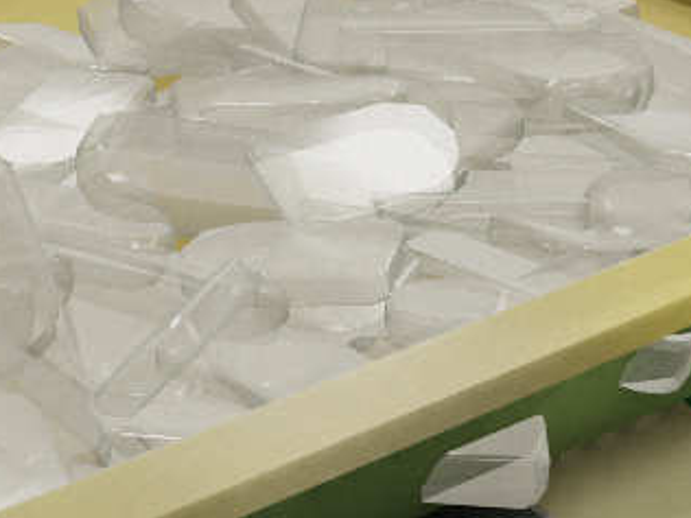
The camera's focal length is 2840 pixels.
more remote of the point at (517, 407) and the point at (136, 481) = point at (517, 407)
depth of the point at (418, 392) (centimeters) = 36
the point at (549, 407) depth value (centimeters) = 41
